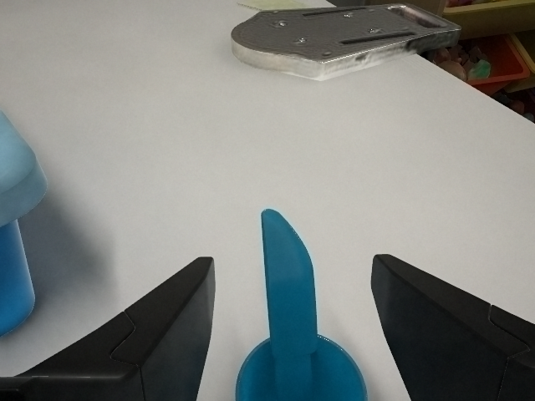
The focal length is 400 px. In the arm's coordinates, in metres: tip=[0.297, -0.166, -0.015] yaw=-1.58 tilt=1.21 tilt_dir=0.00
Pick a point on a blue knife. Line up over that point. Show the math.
Blue knife: at (291, 305)
Going straight down, the gripper lands at: (289, 347)
Gap right in the image ≈ 0.001 m
Gap up in the image ≈ 0.008 m
Image right, in the arm's axes = (cos(yaw), sin(yaw)) = (cos(-1.58), sin(-1.58)) = (-0.009, -1.000)
Image up, in the arm's axes = (-sin(yaw), cos(yaw)) = (1.000, -0.009)
Move = gap right × image right + gap up × image up = 0.001 × (-0.009, -1.000) + 0.008 × (1.000, -0.009) = (0.008, -0.001) m
New position = tip + move = (0.297, -0.166) + (0.008, -0.001) = (0.305, -0.167) m
Length of the move = √(0.008² + (-0.001)²) = 0.008 m
Lined up already (within 0.02 m)? 0.008 < 0.02, so yes
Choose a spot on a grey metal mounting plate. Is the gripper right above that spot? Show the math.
Grey metal mounting plate: at (352, 42)
Going straight down, the gripper lands at: (289, 347)
Gap right in the image ≈ 0.095 m
Gap up in the image ≈ 0.385 m
Image right, in the arm's axes = (cos(yaw), sin(yaw)) = (cos(-1.58), sin(-1.58)) = (-0.009, -1.000)
Image up, in the arm's axes = (-sin(yaw), cos(yaw)) = (1.000, -0.009)
Move = gap right × image right + gap up × image up = 0.095 × (-0.009, -1.000) + 0.385 × (1.000, -0.009) = (0.384, -0.098) m
New position = tip + move = (0.297, -0.166) + (0.384, -0.098) = (0.681, -0.264) m
Length of the move = √(0.384² + (-0.098)²) = 0.396 m
Lined up (within 0.02 m)? 0.396 ≥ 0.02, so no
